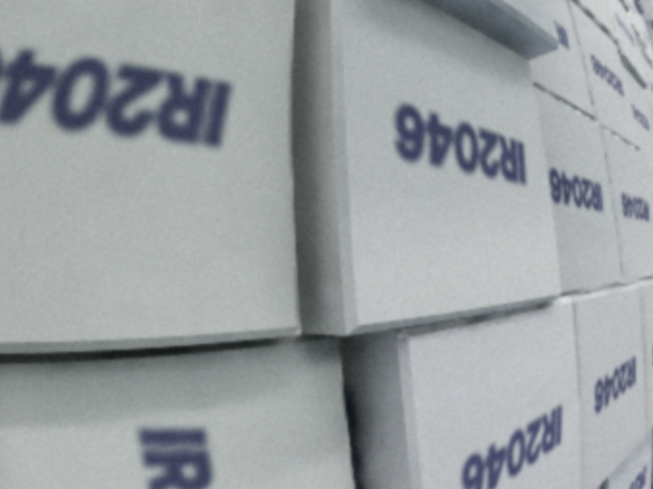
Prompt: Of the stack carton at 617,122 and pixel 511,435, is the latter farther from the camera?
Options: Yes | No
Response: No

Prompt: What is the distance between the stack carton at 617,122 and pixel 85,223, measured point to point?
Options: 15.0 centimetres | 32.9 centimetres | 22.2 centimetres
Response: 15.0 centimetres

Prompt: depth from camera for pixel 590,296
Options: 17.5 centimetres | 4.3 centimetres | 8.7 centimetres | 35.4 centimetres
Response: 8.7 centimetres

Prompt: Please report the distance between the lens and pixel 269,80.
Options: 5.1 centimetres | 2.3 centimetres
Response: 5.1 centimetres

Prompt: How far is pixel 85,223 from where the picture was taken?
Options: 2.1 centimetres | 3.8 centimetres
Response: 3.8 centimetres

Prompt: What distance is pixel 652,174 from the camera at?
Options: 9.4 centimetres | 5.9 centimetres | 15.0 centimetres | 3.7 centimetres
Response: 15.0 centimetres

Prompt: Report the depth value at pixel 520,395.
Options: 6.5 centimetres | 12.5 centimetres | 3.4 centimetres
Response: 6.5 centimetres

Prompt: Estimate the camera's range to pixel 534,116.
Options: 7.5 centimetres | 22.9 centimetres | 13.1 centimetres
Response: 7.5 centimetres

